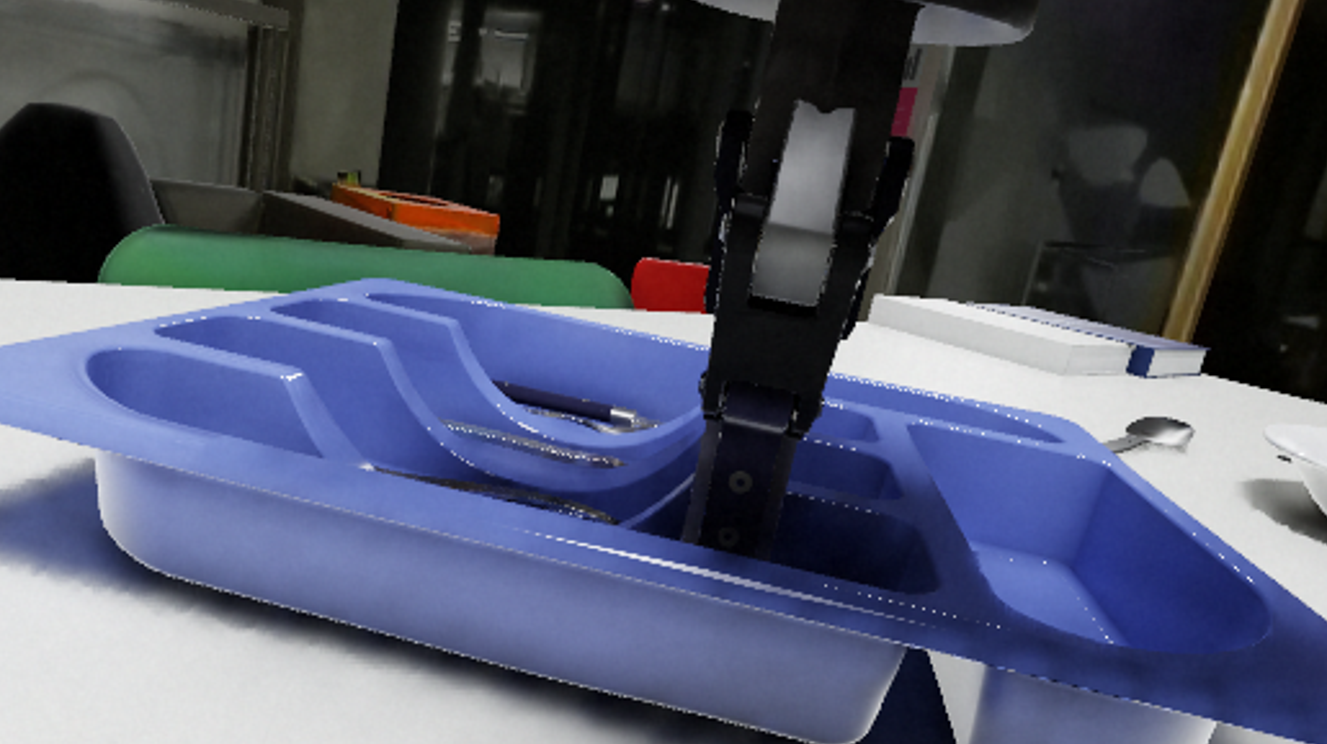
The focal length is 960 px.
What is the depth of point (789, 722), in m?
0.215
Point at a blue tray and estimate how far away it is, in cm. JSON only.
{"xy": [1078, 716], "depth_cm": 19.7}
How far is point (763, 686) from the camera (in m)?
0.213
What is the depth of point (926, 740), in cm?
23.4
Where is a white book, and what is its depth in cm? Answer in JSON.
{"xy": [993, 341], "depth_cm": 101.3}
